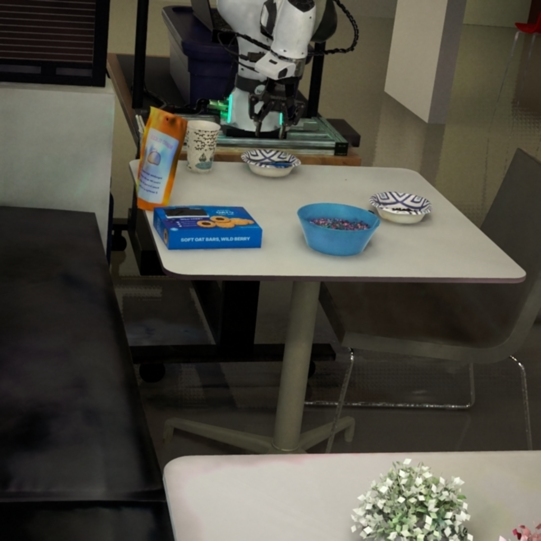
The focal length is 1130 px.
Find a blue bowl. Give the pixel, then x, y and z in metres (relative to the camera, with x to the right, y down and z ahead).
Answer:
(320, 236), at (0.102, -0.069, 2.329)

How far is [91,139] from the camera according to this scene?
10.325ft

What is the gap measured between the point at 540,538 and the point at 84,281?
1.670 metres

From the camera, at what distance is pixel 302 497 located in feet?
4.907

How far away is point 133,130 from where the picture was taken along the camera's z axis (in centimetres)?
321.1

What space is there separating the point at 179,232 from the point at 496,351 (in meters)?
0.933

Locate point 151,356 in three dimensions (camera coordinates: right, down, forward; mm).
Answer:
(-340, 246, 3249)

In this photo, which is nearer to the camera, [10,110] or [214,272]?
[214,272]

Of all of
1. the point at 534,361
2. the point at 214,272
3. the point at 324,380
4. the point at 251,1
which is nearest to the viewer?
the point at 214,272

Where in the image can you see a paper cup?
(203, 151)

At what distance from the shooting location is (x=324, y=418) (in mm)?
3254

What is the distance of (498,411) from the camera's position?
3.417 metres

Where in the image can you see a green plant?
[393,511]

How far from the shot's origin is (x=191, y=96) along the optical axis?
11.015ft

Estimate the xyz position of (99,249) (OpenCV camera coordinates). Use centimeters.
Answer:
(-44.7, -5.4, 296.2)

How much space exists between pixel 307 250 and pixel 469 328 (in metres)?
0.702

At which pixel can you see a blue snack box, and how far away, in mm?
(218,229), 2312 mm

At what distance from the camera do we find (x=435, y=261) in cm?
238.2

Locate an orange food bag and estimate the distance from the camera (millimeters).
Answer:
(152, 163), 2490 millimeters

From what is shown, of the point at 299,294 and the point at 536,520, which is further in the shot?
the point at 299,294

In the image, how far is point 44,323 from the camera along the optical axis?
8.171 feet

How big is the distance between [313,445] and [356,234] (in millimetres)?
802
